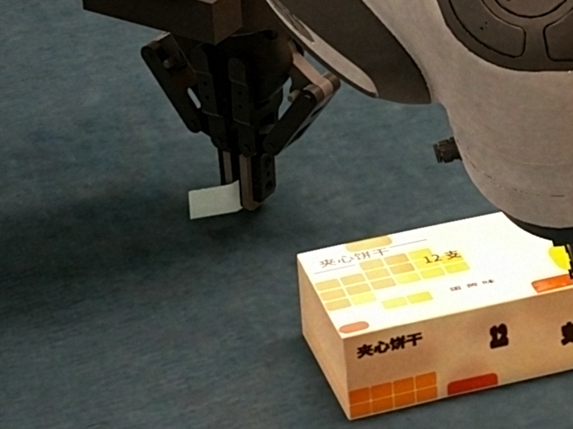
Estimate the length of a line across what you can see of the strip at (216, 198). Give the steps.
Physical span ~ 3.0 cm
Edges: (189, 203), (239, 195)
Span in pixels = sqrt((239 - 189)**2 + (203 - 195)**2) = 51 px
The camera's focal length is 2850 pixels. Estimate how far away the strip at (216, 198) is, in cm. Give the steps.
Distance = focal length * physical span / span in pixels = 2850 * 3.0 / 51 = 167.6 cm
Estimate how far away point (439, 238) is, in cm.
154.3
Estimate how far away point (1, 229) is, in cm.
166.8
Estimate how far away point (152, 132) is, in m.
1.763
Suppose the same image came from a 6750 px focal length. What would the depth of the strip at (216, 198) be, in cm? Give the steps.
Distance = focal length * physical span / span in pixels = 6750 * 3.0 / 51 = 397.1 cm
